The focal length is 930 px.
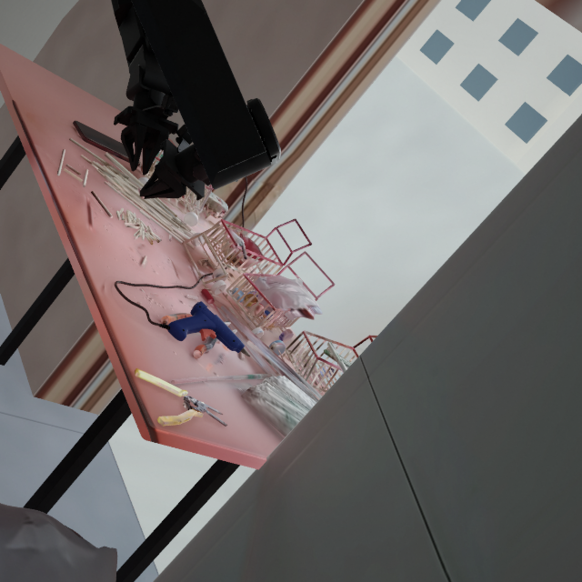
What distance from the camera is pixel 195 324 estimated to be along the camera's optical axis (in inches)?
59.95

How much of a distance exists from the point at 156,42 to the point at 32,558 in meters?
0.665

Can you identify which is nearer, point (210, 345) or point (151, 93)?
point (210, 345)

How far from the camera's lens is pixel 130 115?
165.9 centimetres

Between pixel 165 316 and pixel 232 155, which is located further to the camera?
pixel 165 316

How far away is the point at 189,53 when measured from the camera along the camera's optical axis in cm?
120.4

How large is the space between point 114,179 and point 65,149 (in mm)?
112

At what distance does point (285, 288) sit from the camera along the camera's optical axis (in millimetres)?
1778

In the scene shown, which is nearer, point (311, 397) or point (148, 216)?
point (311, 397)

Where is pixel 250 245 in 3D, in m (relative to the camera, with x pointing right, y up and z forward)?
(-0.084, 0.093, 1.926)

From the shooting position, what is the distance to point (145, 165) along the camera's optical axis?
167.1 centimetres

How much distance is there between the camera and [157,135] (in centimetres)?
166.2

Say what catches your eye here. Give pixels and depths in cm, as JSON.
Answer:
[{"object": "black phone", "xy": [115, 150], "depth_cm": 201.8}, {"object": "pink frame stick cart", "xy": [310, 244], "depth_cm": 189.4}, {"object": "blue hot glue gun", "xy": [198, 312], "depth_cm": 154.9}]

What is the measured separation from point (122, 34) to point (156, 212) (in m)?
0.354

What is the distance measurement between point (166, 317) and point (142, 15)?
0.497 meters

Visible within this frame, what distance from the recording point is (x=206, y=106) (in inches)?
47.62

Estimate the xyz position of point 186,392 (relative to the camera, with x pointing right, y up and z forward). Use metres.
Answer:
(-0.152, -0.148, 1.359)

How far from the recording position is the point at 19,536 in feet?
3.669
